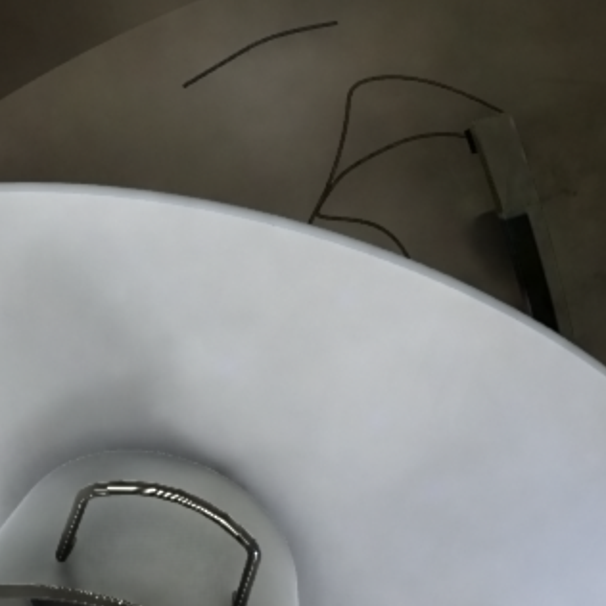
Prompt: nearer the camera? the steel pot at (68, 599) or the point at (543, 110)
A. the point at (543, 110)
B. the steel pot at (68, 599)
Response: B. the steel pot at (68, 599)

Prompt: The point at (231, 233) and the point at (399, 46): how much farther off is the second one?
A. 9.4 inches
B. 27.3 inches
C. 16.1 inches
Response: B. 27.3 inches

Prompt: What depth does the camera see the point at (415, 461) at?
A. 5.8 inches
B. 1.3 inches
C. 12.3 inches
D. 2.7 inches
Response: A. 5.8 inches

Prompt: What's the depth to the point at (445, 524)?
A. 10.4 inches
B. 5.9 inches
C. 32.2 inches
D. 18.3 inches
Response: B. 5.9 inches

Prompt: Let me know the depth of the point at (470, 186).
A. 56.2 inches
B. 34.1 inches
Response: B. 34.1 inches

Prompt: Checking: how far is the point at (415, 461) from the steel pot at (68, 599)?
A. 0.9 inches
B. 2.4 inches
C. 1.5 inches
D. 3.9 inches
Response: D. 3.9 inches

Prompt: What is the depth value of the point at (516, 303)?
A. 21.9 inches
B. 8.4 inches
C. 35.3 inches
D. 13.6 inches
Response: C. 35.3 inches

